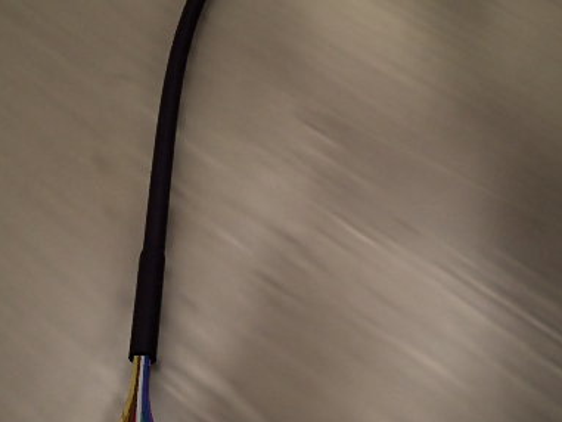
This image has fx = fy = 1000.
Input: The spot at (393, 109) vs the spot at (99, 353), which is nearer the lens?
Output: spot at (99, 353)
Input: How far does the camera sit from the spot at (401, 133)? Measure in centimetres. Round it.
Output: 24
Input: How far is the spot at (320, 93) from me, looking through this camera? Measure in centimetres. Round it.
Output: 25
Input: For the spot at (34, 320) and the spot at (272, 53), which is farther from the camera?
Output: spot at (272, 53)
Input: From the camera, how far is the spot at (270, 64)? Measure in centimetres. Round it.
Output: 26
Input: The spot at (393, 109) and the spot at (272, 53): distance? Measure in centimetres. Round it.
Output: 4
